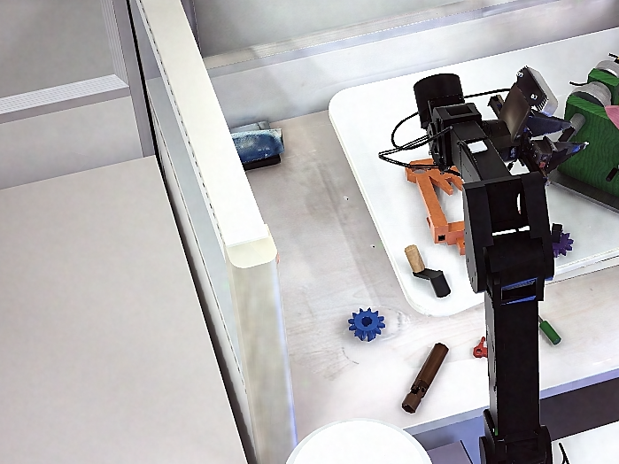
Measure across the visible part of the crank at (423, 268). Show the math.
True size ≈ 8.5 cm
Edge pixels: (404, 250), (449, 293)
Size in pixels = √((449 - 404)² + (293 - 250)²) = 62 px
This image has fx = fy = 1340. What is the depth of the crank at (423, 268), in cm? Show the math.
Distance = focal length × true size / size in pixels = 1340 × 8.5 / 62 = 183.7 cm
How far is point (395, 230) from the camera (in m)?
1.90
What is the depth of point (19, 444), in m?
1.74
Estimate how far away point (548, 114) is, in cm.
167.0
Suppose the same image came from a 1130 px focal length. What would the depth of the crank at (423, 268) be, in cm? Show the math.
Distance = focal length × true size / size in pixels = 1130 × 8.5 / 62 = 154.9 cm
